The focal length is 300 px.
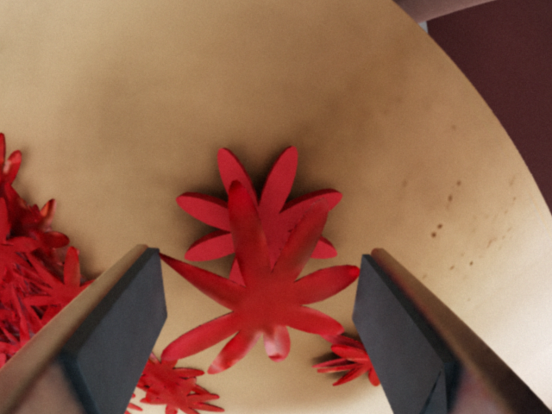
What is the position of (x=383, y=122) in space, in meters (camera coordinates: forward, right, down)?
(0.108, 0.041, -0.032)

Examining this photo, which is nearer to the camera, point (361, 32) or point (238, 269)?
point (361, 32)

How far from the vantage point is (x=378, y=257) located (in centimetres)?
7.2

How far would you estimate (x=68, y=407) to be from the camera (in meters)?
0.031

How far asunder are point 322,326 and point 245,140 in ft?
0.226

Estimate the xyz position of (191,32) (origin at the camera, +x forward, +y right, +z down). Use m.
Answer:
(0.093, -0.029, -0.062)

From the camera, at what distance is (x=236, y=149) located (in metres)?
0.110

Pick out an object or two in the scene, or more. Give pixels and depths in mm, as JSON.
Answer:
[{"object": "red cutout", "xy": [250, 312], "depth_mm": 77}]

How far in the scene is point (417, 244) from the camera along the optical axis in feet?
0.422

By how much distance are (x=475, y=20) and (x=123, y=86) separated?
3.570 feet

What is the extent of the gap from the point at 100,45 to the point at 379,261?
0.120 m

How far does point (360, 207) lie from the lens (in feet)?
0.396

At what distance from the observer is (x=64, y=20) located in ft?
0.278

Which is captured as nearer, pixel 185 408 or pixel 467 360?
pixel 467 360

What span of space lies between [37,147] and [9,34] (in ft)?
0.189

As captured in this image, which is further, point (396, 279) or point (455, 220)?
point (455, 220)

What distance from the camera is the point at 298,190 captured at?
117 mm

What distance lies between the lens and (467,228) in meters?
0.127
